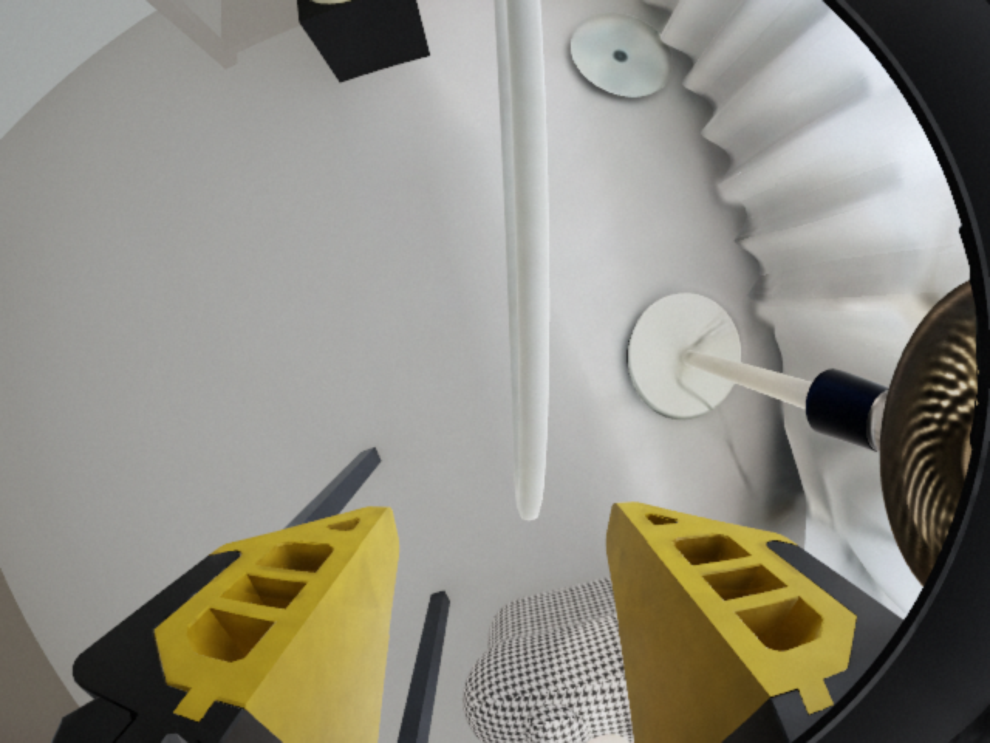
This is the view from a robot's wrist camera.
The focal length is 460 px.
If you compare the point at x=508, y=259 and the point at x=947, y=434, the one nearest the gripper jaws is the point at x=508, y=259.
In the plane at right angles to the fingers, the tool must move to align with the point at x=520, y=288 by three millimetres to the right and forty-eight millimetres up.
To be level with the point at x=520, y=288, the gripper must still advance sixteen millimetres.
